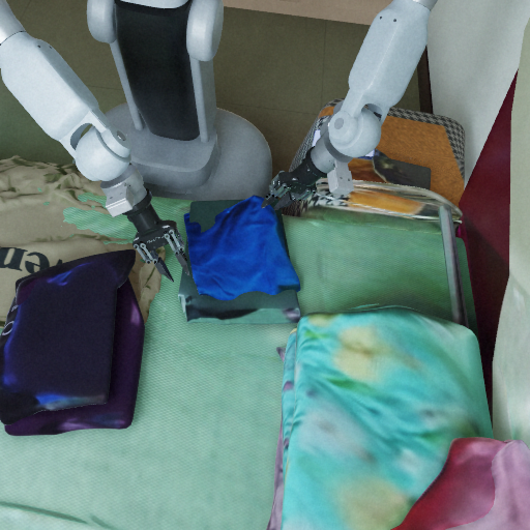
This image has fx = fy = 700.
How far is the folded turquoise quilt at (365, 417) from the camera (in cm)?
118.5
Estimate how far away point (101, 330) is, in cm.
128.5
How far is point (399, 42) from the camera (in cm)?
124.0
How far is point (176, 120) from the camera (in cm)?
174.3
